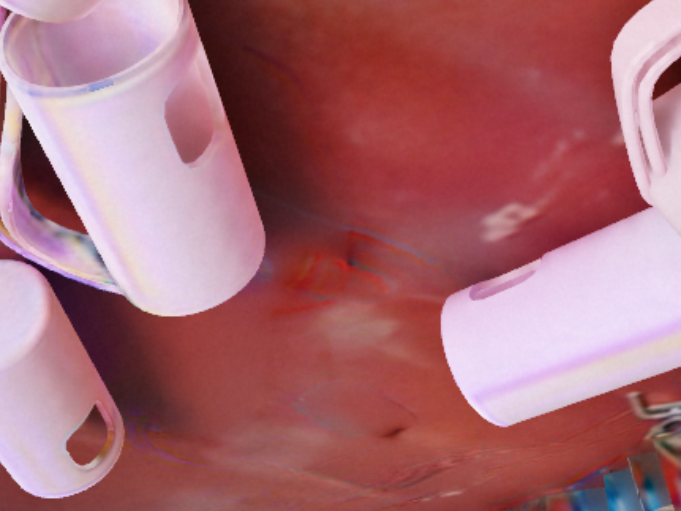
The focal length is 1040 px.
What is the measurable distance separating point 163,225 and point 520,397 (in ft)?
0.285

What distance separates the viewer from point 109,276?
20.2 centimetres

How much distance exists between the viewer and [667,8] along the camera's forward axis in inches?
6.38

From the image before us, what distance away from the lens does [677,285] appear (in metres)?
0.196

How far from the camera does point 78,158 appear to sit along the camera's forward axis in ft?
0.529

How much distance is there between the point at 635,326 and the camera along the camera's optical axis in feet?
0.659

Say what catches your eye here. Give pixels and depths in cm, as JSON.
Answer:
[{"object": "pink hollow cylinder", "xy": [154, 146], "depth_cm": 16.1}]

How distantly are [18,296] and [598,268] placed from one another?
0.399 ft

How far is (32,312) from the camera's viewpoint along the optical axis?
0.722 ft

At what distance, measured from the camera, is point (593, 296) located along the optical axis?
0.671 feet

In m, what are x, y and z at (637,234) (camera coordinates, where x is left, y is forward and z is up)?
(-0.057, 0.203, 0.004)

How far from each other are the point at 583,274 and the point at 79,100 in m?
0.106

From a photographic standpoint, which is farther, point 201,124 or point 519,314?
point 519,314

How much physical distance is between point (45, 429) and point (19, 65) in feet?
0.329

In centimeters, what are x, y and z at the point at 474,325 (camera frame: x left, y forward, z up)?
(-2.8, 21.9, -1.4)

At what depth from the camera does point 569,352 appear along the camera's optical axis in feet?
0.683

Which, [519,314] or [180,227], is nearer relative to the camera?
[180,227]
